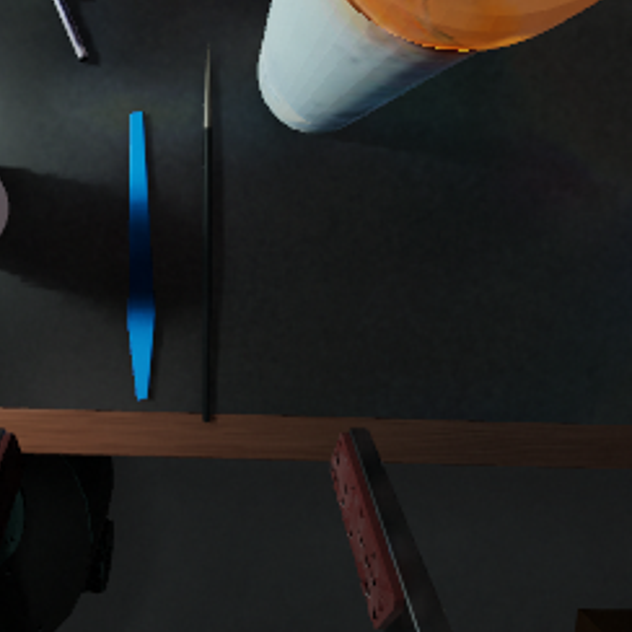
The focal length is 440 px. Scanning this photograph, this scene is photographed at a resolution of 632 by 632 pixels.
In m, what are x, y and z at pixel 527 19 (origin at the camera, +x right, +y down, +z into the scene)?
(0.034, -0.057, 0.097)

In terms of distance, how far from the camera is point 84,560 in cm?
69.0

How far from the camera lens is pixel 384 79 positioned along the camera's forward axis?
0.435 feet

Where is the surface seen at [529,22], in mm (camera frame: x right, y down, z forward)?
(35, -57, 98)

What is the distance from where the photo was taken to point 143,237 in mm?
192

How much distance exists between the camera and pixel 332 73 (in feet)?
0.447

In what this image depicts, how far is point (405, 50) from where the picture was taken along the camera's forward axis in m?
0.112

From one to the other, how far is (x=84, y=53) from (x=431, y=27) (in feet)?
0.521

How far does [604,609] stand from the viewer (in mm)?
1347

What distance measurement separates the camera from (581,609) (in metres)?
1.328

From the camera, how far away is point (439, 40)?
99 millimetres
